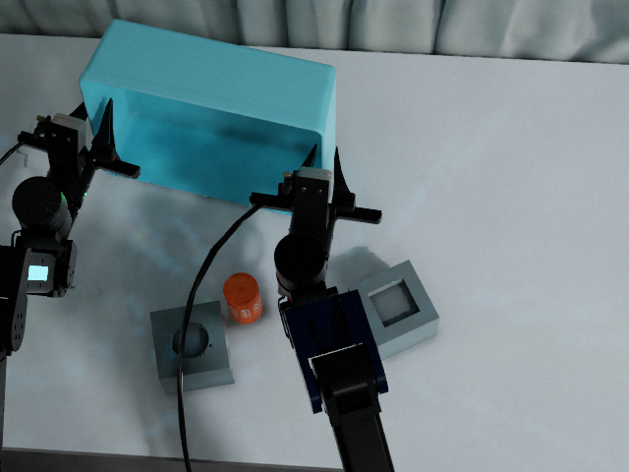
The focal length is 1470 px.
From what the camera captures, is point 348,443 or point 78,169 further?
point 78,169

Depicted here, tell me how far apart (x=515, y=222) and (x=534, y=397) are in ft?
0.82

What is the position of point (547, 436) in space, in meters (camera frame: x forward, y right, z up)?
(1.929, 0.307, -0.263)

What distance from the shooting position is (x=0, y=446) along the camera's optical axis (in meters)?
1.68

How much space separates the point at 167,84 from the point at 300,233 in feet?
0.85

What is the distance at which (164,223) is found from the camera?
205.1 centimetres

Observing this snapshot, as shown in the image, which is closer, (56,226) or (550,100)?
(56,226)

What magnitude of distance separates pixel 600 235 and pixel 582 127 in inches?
6.49

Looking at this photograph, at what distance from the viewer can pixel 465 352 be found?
197.3cm

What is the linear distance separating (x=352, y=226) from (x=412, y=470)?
1.150 ft

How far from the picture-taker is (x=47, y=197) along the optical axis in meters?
1.83

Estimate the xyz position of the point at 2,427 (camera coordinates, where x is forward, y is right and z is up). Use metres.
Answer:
(1.677, -0.357, -0.218)

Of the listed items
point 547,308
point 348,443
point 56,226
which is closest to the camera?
point 348,443

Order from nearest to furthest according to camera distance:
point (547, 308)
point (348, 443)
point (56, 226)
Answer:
point (348, 443) < point (56, 226) < point (547, 308)

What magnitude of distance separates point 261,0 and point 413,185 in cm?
33.2

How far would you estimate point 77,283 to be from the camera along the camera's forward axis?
6.640ft

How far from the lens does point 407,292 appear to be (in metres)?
1.94

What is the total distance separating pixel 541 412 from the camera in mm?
1940

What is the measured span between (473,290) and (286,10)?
0.47 meters

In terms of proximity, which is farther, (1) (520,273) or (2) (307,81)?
(1) (520,273)

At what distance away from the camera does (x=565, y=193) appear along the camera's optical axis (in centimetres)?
205.0

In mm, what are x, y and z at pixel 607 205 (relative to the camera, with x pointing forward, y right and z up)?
(2041, 408, 43)

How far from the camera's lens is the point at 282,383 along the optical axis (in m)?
1.97
